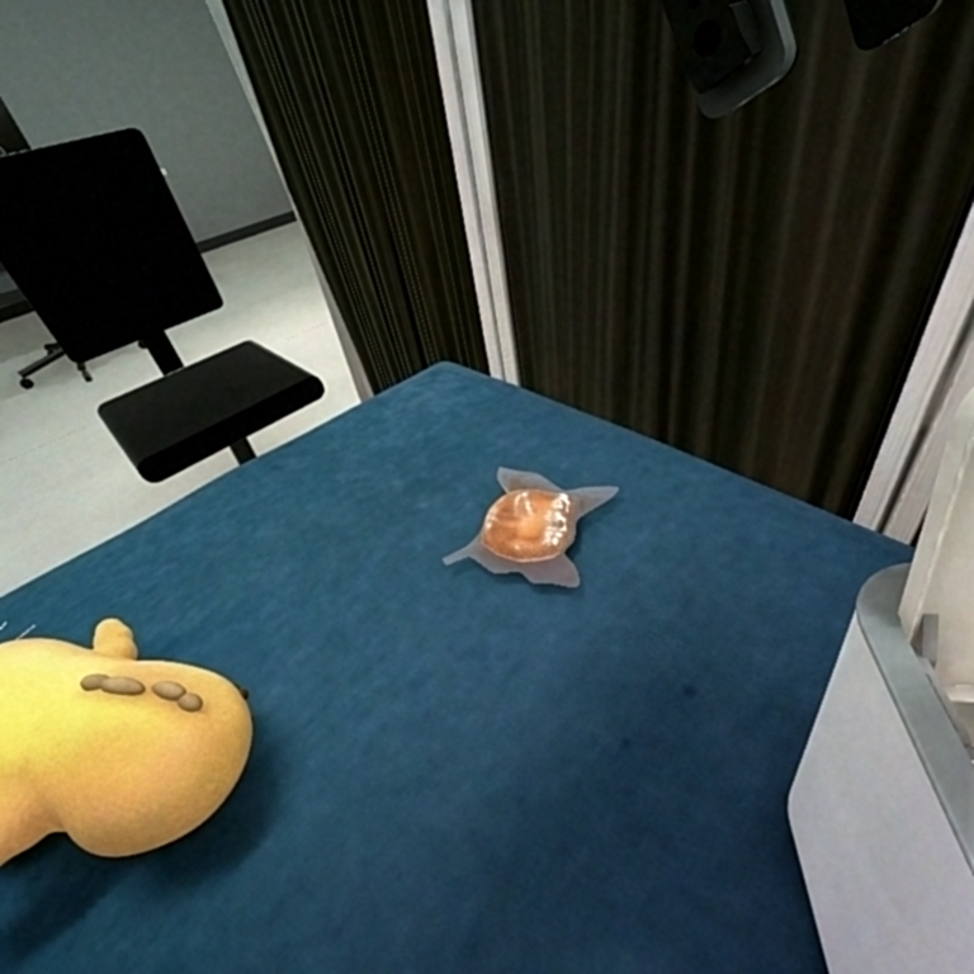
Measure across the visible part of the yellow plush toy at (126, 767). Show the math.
Real span ~ 14.3 cm
Opposite edges: (126, 626), (126, 856)
Span in pixels = 856 - 626 = 230 px
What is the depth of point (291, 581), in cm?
46.0
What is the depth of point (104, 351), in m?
1.36
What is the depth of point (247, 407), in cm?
122.2
